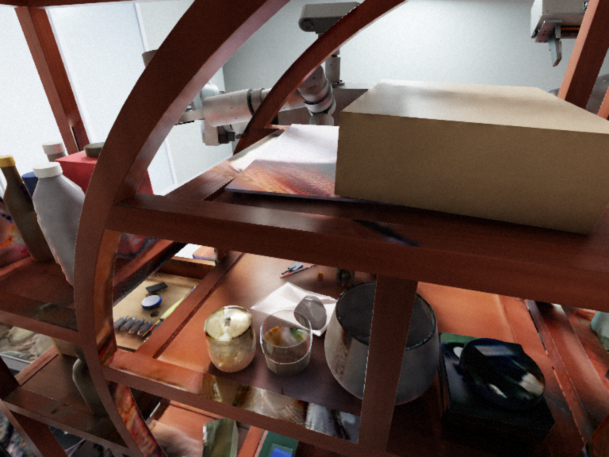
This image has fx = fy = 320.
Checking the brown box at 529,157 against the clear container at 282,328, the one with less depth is the brown box.
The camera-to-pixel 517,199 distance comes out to 9.3 inches.
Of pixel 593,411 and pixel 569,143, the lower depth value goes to pixel 569,143.
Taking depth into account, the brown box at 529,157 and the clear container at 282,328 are 13.5 inches apart.
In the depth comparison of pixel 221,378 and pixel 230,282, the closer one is pixel 221,378.
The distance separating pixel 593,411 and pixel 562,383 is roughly 2.0 inches.
